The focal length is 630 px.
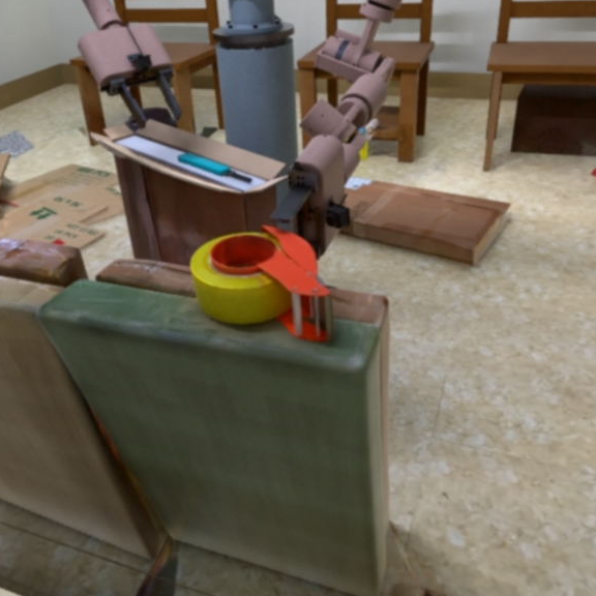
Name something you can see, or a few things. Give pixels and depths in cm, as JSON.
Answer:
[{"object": "orange tape dispenser", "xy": [278, 256], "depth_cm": 71.6}, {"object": "green wrapped package", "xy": [228, 415], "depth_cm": 80.7}, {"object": "flat brown cardboard parcel", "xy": [468, 217], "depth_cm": 223.5}]

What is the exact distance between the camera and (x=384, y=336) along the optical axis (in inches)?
31.69

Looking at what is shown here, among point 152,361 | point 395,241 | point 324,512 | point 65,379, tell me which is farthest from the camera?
point 395,241

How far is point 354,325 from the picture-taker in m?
0.696

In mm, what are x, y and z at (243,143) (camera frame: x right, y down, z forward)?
(-127, -362, 1441)

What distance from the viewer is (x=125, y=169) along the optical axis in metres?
1.336

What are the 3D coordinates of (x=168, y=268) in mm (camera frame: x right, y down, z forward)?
(-185, -42, 882)

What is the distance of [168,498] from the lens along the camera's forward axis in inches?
43.09

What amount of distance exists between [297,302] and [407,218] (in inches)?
65.18

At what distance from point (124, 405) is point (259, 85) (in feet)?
2.631

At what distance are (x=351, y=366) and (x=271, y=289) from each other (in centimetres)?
12.3

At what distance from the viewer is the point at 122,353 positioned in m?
0.770

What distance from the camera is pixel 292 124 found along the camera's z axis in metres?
1.457

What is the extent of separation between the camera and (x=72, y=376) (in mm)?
867

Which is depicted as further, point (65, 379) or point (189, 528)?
point (189, 528)

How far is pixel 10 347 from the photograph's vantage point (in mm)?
846

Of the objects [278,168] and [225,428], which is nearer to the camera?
[225,428]

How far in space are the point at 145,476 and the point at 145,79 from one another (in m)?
0.716
